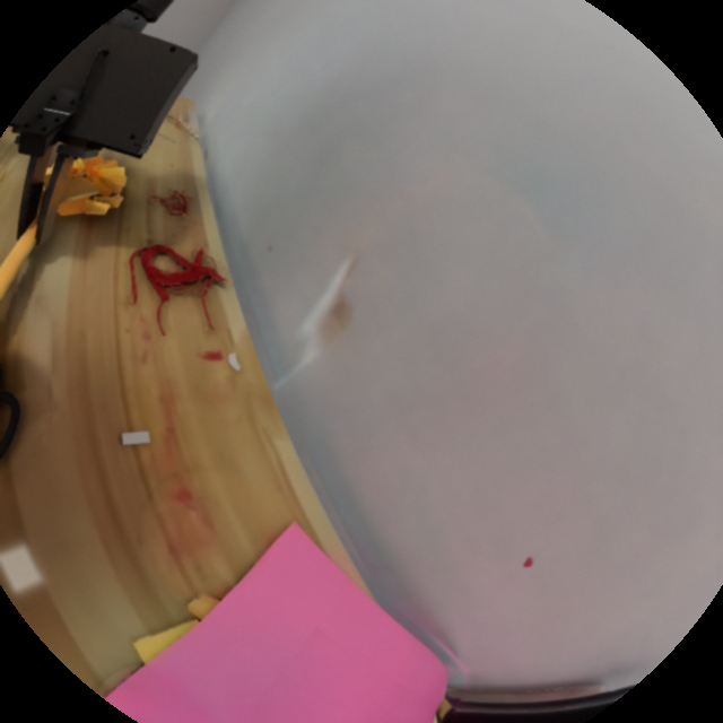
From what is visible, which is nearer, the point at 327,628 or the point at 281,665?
the point at 281,665

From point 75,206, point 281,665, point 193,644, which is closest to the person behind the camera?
point 193,644

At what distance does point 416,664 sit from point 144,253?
482 mm

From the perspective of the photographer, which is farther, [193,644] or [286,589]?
[286,589]

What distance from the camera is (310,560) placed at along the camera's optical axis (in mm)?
191

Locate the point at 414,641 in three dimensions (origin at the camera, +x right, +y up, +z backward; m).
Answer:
(0.053, -0.281, -0.195)

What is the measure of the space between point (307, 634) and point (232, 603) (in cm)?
6.5

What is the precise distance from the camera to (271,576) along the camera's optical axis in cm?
16.3

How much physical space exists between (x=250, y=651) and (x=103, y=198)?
0.401 metres

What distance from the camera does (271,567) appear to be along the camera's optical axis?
0.167 metres

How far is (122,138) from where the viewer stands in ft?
0.351

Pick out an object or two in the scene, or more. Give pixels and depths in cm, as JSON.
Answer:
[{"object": "yellow paper", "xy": [172, 633], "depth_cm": 9.4}]

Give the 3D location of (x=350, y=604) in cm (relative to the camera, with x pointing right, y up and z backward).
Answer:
(-0.9, -20.5, -18.7)

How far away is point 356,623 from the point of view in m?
0.178

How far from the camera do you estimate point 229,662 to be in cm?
10.0

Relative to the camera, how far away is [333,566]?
201 millimetres

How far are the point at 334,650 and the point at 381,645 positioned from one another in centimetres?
5.4

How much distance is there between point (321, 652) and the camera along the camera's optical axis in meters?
0.142
